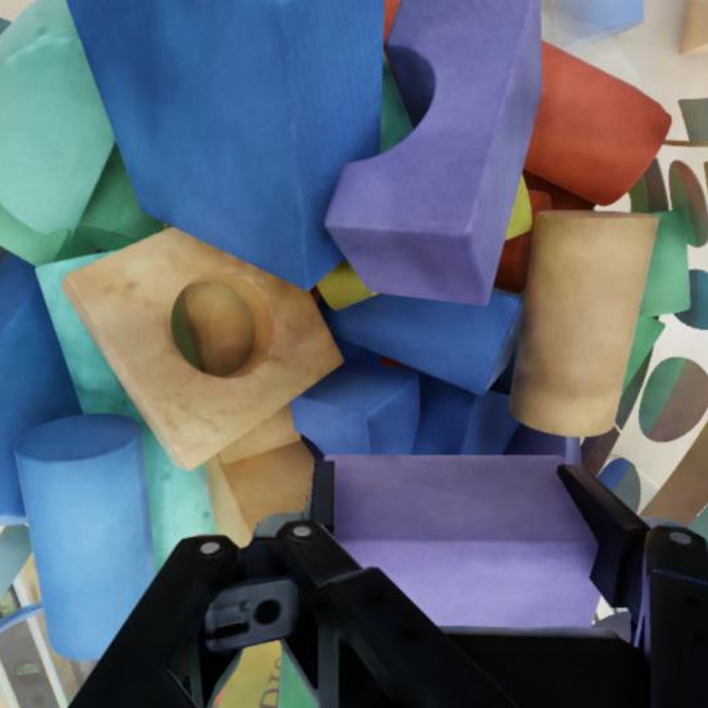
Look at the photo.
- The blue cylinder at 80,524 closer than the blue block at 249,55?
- No.
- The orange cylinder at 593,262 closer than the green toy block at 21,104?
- No.
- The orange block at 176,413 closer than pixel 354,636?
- No.
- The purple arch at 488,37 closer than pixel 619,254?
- Yes.
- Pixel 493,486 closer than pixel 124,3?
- No.
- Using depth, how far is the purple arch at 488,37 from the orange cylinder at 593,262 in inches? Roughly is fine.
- About 3 in.
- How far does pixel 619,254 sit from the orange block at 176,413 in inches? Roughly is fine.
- About 6 in.
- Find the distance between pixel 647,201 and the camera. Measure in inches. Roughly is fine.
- About 9 in.
